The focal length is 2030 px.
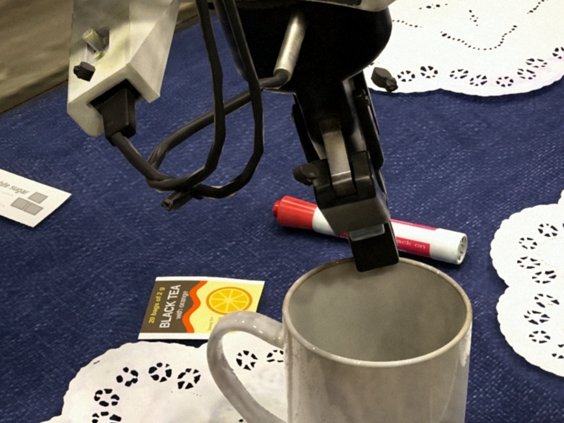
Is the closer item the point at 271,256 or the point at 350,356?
the point at 350,356

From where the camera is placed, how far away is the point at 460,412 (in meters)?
0.979

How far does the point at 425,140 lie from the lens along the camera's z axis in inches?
51.12

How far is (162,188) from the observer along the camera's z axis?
79.8 centimetres

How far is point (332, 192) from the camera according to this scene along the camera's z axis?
908mm

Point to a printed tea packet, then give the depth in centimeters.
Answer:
(203, 304), 117.0 centimeters

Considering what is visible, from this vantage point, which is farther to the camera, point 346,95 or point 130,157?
point 346,95

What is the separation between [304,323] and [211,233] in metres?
0.246

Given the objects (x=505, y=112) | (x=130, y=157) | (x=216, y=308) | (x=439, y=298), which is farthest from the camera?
(x=505, y=112)

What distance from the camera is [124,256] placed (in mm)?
1214

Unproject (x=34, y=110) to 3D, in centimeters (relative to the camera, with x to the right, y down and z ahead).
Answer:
(-16.5, -6.7, 135.6)

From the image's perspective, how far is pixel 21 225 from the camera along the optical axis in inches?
49.37

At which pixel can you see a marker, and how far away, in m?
(415, 239), 1.191 m

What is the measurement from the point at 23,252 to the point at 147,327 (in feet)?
0.365

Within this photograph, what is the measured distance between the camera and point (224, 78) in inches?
54.16

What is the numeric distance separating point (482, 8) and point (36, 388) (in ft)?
1.537

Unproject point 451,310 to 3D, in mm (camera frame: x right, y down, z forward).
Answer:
(82, 48, 991)

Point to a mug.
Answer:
[401,367]

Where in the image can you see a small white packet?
(9,191)

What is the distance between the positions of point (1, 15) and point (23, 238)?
1.728m

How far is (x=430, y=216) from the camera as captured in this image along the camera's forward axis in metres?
1.237
